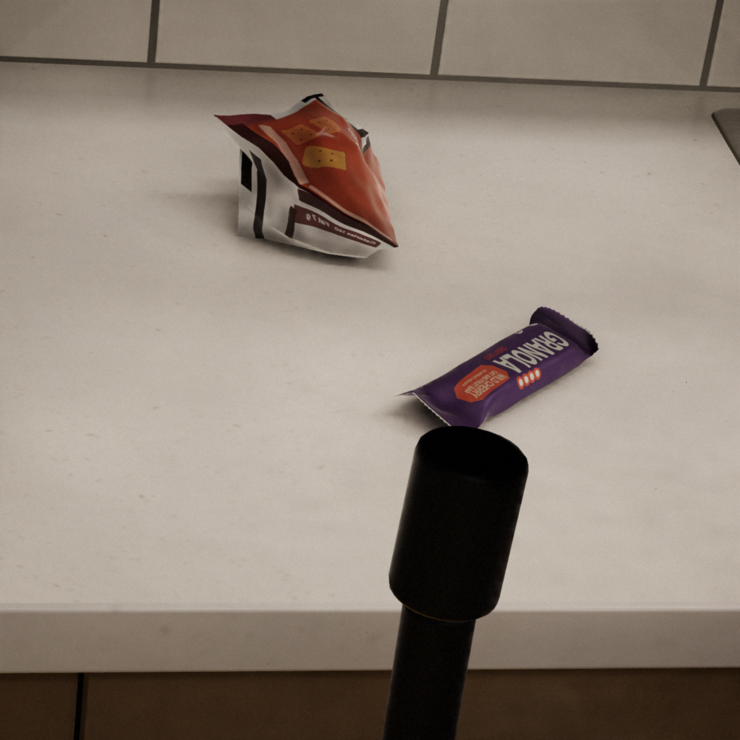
**Question:** How much distance separates the camera from point (648, 294)? Tell me briefly.
**Answer:** I'd estimate 4.8 ft.

**Question:** How far off is the purple snack bar at pixel (455, 402) from whoever took this picture? Tell me briefly.
**Answer:** The depth is 4.3 ft.

**Question:** Can you measure the orange snack bag at pixel (310, 200) to the purple snack bar at pixel (455, 402)? Tell me briefly.
**Answer:** About 0.6 ft apart.

**Question:** Can you tell if point (318, 514) is more than 3 ft away from the camera? Answer yes or no.
**Answer:** yes

